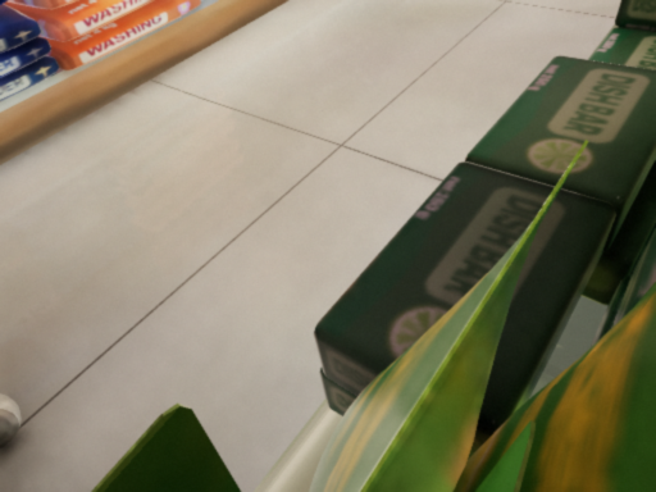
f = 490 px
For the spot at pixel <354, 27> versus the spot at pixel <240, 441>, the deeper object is the spot at pixel <354, 27>.
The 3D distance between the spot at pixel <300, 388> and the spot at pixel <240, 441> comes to 96mm.
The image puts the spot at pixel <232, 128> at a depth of 1079mm.
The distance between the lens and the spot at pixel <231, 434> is 599mm.
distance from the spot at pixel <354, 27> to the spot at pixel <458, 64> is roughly 361mm
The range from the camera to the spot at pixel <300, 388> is 633mm.
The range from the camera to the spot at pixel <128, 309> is 752mm.
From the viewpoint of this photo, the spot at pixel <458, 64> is 1181mm away.
